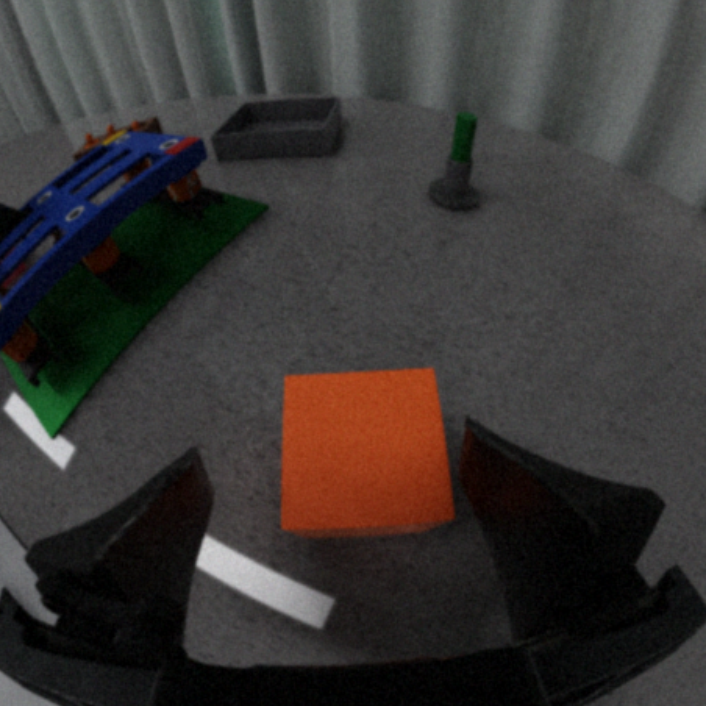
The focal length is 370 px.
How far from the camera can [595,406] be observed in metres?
0.192

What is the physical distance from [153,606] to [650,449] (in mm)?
260

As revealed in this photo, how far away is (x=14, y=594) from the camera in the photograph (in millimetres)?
192

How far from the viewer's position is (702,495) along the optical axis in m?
0.153

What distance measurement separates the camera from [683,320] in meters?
0.228

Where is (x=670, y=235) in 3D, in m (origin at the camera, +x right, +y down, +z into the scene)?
(0.363, -0.137, 0.292)

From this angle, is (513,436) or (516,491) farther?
(513,436)

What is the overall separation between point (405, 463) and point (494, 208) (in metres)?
0.261

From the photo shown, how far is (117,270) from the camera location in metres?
0.216

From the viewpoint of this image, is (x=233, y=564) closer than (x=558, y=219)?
Yes

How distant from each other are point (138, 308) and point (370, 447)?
20.8 cm

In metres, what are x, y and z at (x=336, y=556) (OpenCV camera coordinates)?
(-0.007, 0.097, 0.156)

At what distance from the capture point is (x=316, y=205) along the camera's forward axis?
0.965 ft

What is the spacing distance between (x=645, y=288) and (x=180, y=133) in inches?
23.04

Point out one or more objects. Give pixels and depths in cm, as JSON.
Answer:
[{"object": "green rod", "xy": [464, 135], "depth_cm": 23.9}, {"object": "orange block", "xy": [374, 463], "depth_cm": 12.1}, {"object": "bin", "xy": [303, 124], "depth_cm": 38.4}]

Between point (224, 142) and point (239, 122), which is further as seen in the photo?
point (239, 122)

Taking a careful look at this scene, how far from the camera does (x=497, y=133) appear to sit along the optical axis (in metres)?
0.383

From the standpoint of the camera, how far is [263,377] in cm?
20.8
